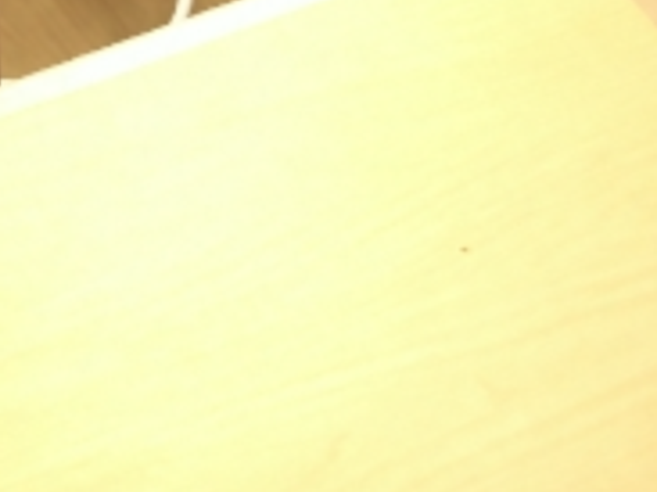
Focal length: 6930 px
(1) Depth reading at the spot at 364,332, in cm? Leave out the unit.
Solution: 262
(2) Depth reading at the spot at 138,483, in cm? Leave out the unit.
Solution: 256
(3) Depth reading at the spot at 472,188, in cm? Leave out the unit.
Solution: 268
(4) Depth reading at the spot at 249,278, in cm? Leave out the unit.
Solution: 264
(5) Depth reading at the spot at 235,472, in cm? Leave out the unit.
Solution: 257
(6) Depth reading at the spot at 5,457, in cm? Leave out the unit.
Solution: 256
